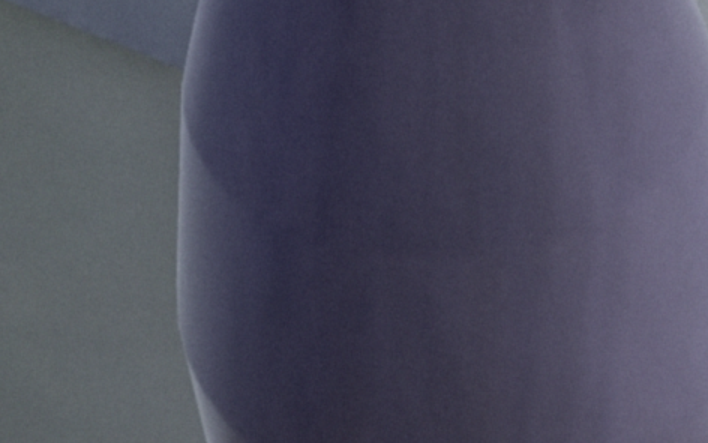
pixel 645,343 depth from viewpoint (cm): 5.1
pixel 368,206 camera distance (cm): 4.7
deeper object, pixel 21,60 vs pixel 221,280: pixel 21,60
depth at pixel 287,44 (cm): 4.6
depth to pixel 275,72 (cm): 4.6
direct distance pixel 21,60–pixel 287,44 (cm): 11.4
pixel 704,365 camera range (cm): 5.4
